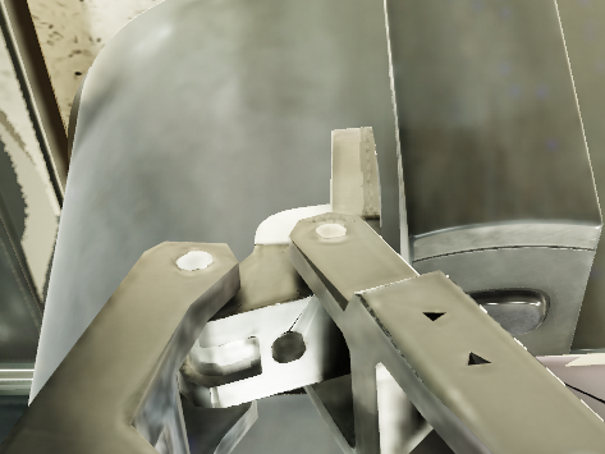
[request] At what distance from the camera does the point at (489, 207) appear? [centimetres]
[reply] 15.1 centimetres
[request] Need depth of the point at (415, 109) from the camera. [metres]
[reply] 0.163 metres
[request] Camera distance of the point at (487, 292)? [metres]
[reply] 0.165 metres
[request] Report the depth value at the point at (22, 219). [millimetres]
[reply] 314 millimetres
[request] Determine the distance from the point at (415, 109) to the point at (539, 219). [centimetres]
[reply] 3.1 centimetres
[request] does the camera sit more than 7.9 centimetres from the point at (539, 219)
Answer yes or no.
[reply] yes
